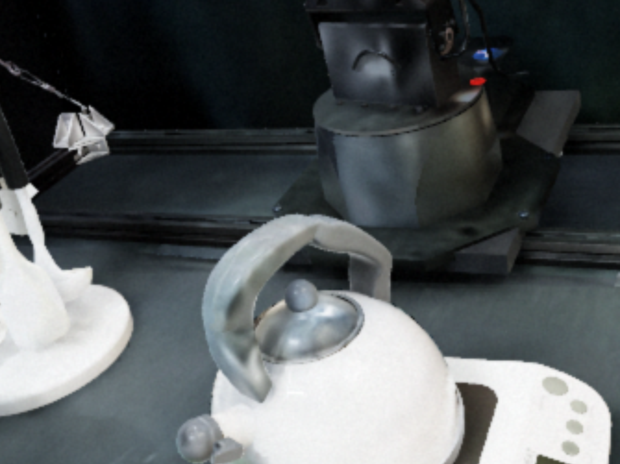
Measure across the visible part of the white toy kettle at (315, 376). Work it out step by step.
Actual size: about 12.6 cm
Opposite edges: (177, 449), (418, 323)
Size in pixels = sqrt((418 - 177)^2 + (449 - 323)^2) = 272 px
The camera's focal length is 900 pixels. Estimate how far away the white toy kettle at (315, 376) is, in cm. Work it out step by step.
Depth = focal length * actual size / size in pixels = 900 * 12.6 / 272 = 41.7 cm
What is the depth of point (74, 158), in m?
0.953
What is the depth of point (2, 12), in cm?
88.8
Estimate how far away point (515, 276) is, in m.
0.613
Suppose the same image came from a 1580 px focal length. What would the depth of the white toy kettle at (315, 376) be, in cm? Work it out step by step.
Depth = focal length * actual size / size in pixels = 1580 * 12.6 / 272 = 73.2 cm
